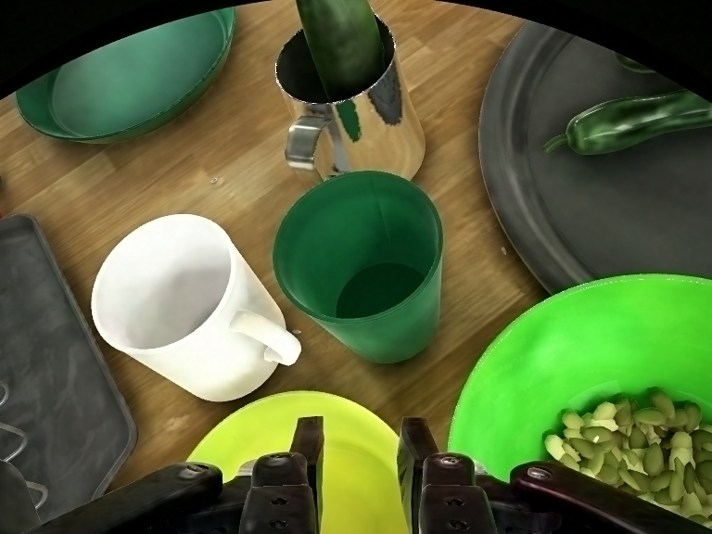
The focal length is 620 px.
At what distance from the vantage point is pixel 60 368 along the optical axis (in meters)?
0.35

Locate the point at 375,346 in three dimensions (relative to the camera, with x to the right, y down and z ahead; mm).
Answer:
(9, 37, 288)

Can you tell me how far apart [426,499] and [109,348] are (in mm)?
309

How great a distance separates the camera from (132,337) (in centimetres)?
30.5

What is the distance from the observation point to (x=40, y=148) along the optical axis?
476mm

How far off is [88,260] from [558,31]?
0.34 metres

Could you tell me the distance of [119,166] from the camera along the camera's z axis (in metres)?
0.45

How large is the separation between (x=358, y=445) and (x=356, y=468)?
0.040 ft

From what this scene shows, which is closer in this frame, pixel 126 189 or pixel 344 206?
pixel 344 206

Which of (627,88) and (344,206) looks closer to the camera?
(344,206)

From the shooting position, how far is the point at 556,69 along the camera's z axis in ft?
1.29

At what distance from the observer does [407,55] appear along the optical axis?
43.3cm

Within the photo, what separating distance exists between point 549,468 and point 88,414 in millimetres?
274

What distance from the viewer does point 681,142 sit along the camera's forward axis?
0.35 meters

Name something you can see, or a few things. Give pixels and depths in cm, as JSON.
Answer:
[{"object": "dark green cup", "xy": [362, 240], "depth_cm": 32.5}, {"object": "white cup", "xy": [178, 280], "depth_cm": 33.6}, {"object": "green vegetable", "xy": [693, 111], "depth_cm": 33.2}]

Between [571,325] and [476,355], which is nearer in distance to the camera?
[571,325]

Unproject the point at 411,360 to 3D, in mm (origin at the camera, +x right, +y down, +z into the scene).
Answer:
(29, 49, 326)

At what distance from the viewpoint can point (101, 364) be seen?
340 mm
